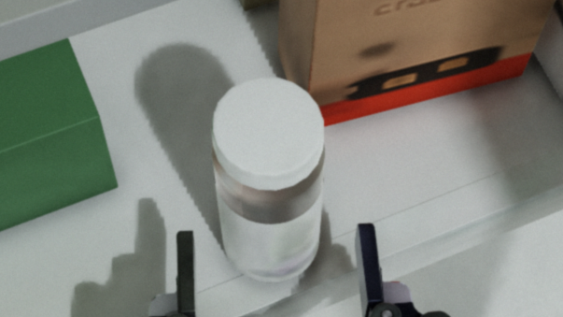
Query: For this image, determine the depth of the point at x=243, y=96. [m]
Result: About 0.447 m from the camera.
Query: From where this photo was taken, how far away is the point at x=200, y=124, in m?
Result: Looks like 0.582 m.
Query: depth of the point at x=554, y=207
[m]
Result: 0.606 m.
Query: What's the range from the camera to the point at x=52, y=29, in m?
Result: It's roughly 0.320 m from the lens.
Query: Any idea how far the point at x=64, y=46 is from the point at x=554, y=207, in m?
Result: About 0.272 m apart.
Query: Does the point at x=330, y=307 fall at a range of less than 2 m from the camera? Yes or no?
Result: Yes
